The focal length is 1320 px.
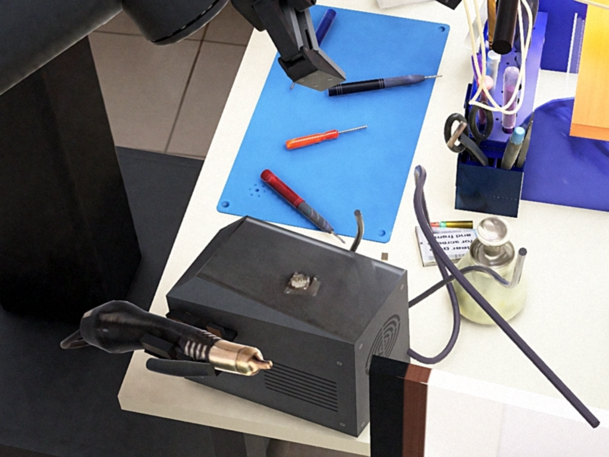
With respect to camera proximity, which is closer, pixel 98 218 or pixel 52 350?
pixel 98 218

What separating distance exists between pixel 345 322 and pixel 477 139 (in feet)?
0.982

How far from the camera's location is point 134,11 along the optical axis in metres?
0.943

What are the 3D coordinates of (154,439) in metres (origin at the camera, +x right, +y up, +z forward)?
(-0.207, -0.290, 1.821)

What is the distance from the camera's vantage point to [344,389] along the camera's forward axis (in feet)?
3.841

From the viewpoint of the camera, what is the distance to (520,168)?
132.7cm

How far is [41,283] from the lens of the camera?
1.877 meters

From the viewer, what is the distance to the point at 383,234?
137.4cm

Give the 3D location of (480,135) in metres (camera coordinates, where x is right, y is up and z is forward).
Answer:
(0.176, 0.093, 1.322)

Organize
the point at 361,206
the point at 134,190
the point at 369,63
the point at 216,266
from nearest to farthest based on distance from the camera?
the point at 216,266, the point at 361,206, the point at 369,63, the point at 134,190

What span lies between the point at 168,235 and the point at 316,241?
88.6cm

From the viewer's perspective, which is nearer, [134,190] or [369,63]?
[369,63]

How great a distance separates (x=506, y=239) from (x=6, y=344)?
94.7 cm

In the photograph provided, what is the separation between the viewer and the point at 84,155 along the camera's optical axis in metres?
1.708

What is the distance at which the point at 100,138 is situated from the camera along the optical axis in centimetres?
175.3

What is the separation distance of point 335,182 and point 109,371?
62.0 cm

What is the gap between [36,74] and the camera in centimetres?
152.5
